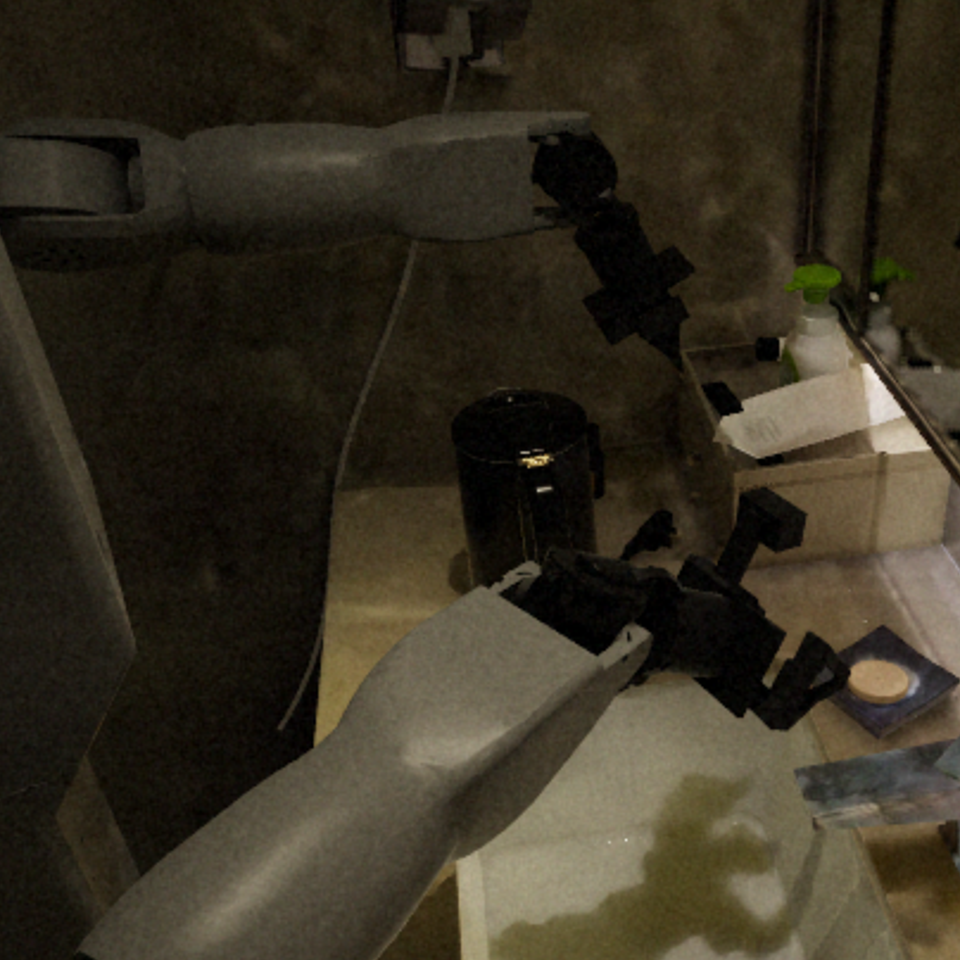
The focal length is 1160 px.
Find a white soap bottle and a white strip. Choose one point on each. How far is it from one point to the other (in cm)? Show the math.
White soap bottle: pixel (811, 355), depth ≈ 106.4 cm
White strip: pixel (856, 402), depth ≈ 107.3 cm
Difference across the image ≈ 6.1 cm
Depth difference = 107.3 − 106.4 = 0.9 cm
Straight-line distance = √(difference across the image² + depth difference²) = √(6.1² + 0.9²) = 6.2 cm
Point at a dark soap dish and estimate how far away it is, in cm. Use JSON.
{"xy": [937, 685], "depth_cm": 92.4}
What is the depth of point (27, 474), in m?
0.455
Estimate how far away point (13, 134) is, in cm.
89.9
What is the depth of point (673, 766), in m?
1.019
